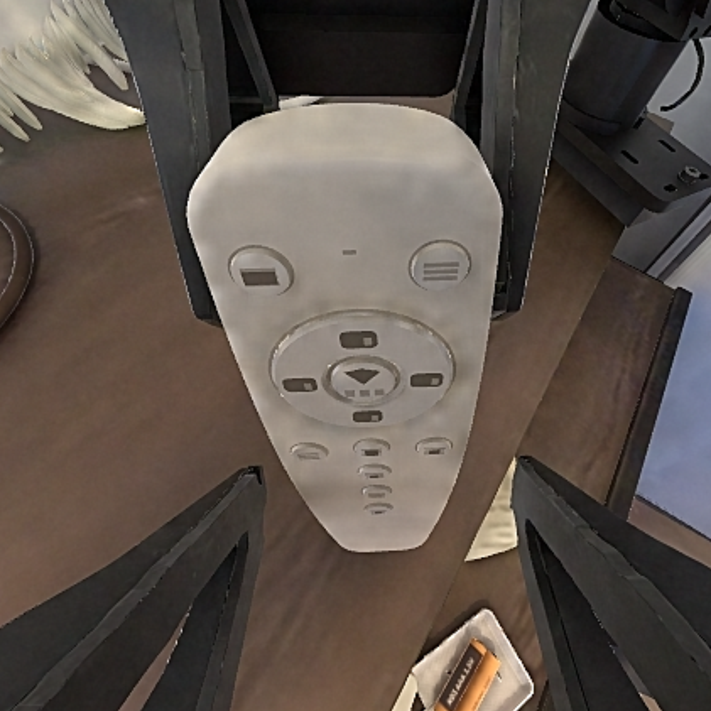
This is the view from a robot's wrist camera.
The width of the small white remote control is 40 mm.
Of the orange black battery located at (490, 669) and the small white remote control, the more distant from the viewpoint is the orange black battery.
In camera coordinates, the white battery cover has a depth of 244 mm.
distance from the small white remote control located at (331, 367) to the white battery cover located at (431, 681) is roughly 282 mm
